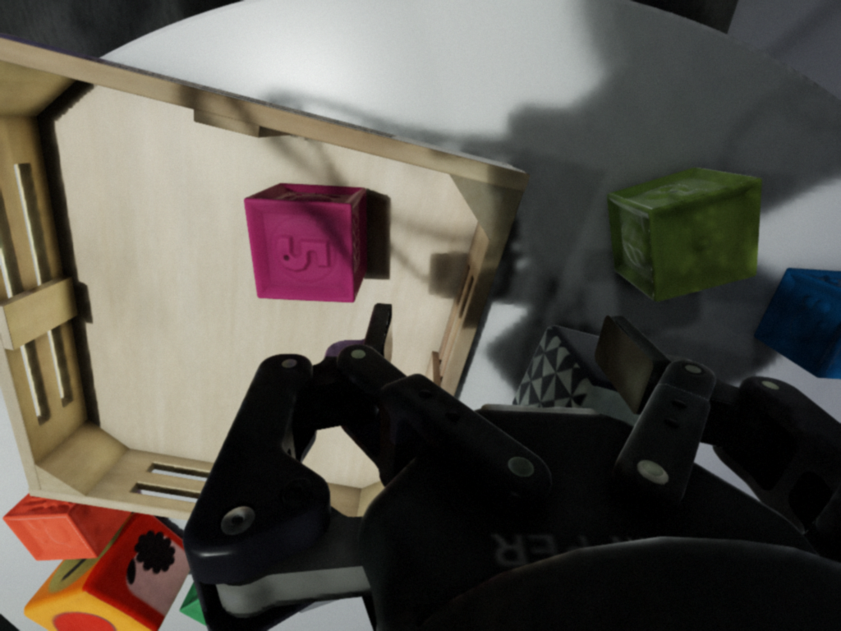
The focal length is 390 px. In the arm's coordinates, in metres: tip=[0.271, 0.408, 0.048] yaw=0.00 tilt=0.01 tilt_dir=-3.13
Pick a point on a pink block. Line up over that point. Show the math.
Pink block: pixel (287, 218)
Going straight down, the gripper lands at: (478, 278)
Error right in the picture ≈ -0.101 m
Error up in the picture ≈ 0.027 m
Picture right, in the arm's axes = (cos(yaw), sin(yaw)) = (cos(0.00), sin(0.00)) = (1.000, 0.000)
Picture up, in the arm's axes = (-sin(yaw), cos(yaw)) = (0.000, 1.000)
Move = error right × picture right + error up × picture up = -0.101 × (1.000, 0.000) + 0.027 × (0.000, 1.000) = (-0.101, 0.027) m
Target = tip + move = (0.271, 0.408) + (-0.101, 0.027) = (0.170, 0.435) m
Distance to move = √((-0.101)² + 0.027²) = 0.105 m
Already lined up (within 0.02 m)? 0.105 ≥ 0.02, so no
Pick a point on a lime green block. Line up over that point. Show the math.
Lime green block: pixel (654, 231)
Going straight down, the gripper lands at: (478, 278)
Error right in the picture ≈ 0.088 m
Error up in the picture ≈ 0.032 m
Picture right, in the arm's axes = (cos(yaw), sin(yaw)) = (cos(0.00), sin(0.00)) = (1.000, 0.000)
Picture up, in the arm's axes = (-sin(yaw), cos(yaw)) = (0.000, 1.000)
Move = error right × picture right + error up × picture up = 0.088 × (1.000, 0.000) + 0.032 × (0.000, 1.000) = (0.088, 0.032) m
Target = tip + move = (0.271, 0.408) + (0.088, 0.032) = (0.359, 0.440) m
Distance to move = √(0.088² + 0.032²) = 0.094 m
Already lined up (within 0.02 m)? 0.094 ≥ 0.02, so no
